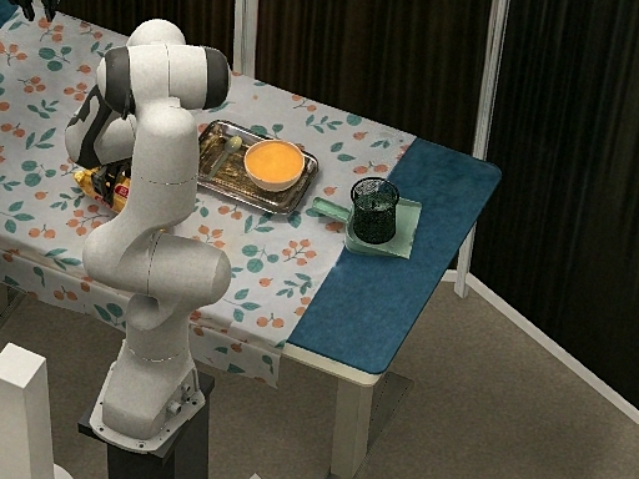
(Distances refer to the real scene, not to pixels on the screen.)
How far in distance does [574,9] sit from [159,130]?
1107mm

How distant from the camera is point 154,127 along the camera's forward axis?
3.600 meters

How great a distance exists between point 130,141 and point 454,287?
137.7 centimetres

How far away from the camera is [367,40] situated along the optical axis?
461.6 centimetres

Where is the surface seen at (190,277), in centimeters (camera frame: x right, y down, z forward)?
(-21.6, 6.4, 372.2)

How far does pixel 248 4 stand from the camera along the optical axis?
4.547m

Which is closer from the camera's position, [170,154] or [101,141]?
[170,154]

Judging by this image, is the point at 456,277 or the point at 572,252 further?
the point at 456,277

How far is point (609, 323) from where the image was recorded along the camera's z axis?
4.807 m

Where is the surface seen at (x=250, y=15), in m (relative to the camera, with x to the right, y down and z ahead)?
(-0.142, -0.459, 4.568)

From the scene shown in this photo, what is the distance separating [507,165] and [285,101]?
0.544m

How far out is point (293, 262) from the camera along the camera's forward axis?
4268 millimetres

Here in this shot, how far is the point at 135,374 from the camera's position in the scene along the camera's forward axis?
3912 mm

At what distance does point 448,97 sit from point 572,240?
1.320ft

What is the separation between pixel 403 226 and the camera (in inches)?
170.90

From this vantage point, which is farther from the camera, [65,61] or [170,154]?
[65,61]

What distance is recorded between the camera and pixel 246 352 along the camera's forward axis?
13.674ft
